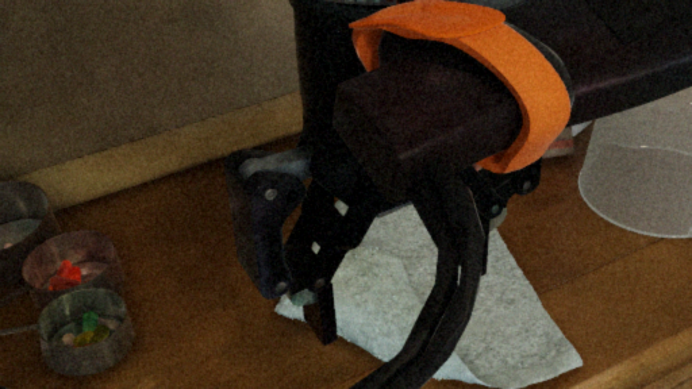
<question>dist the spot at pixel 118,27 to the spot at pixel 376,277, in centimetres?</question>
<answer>30.4 cm</answer>
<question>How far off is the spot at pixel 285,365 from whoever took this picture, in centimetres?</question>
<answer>56.0 cm</answer>
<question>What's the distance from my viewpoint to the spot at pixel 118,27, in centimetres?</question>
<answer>67.3 cm</answer>
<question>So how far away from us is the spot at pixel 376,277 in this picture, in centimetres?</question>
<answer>59.2 cm</answer>
